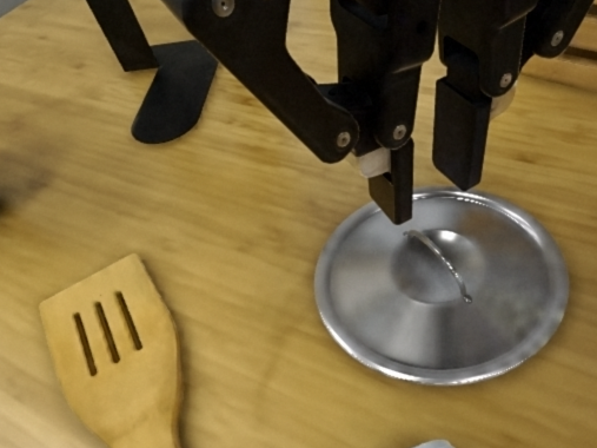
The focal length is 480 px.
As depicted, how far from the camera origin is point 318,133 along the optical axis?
0.130 metres

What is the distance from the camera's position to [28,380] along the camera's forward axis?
0.245 metres

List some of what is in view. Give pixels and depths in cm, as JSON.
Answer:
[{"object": "silver pot lid", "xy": [471, 324], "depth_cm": 20.7}]

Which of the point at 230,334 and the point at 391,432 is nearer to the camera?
the point at 391,432

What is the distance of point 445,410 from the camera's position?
188mm

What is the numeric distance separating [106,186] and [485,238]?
0.248m

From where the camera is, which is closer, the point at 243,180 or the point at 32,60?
the point at 243,180

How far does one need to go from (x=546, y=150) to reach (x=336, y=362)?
17.9 centimetres

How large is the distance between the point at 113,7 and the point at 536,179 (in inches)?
13.21

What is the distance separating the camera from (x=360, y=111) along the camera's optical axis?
13.9 cm

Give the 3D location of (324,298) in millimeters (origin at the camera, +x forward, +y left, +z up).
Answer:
(235, -13, -38)

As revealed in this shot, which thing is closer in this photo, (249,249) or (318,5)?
(249,249)

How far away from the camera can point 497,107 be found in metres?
0.164

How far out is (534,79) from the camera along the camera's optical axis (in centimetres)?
32.9

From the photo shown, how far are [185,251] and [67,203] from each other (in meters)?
0.108

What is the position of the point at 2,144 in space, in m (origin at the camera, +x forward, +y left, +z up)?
(0.410, 0.229, 0.058)

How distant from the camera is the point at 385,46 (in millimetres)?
124

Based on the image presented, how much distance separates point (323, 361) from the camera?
0.710ft
